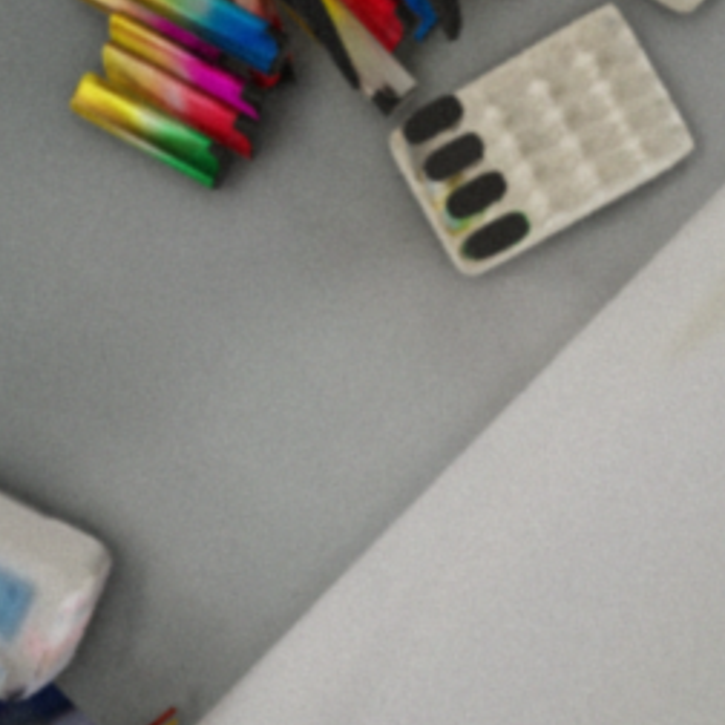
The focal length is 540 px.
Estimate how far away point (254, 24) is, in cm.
23.9
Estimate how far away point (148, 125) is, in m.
0.253
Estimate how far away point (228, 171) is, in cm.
25.9
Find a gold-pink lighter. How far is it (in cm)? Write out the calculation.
Pixel: (125, 33)
Edges: (109, 18), (270, 109)
Size in pixels = √((270 − 109)² + (109 − 18)²) = 185 px
True size ≈ 8.2 cm
Distance = focal length × true size / size in pixels = 540 × 8.2 / 185 = 23.9 cm
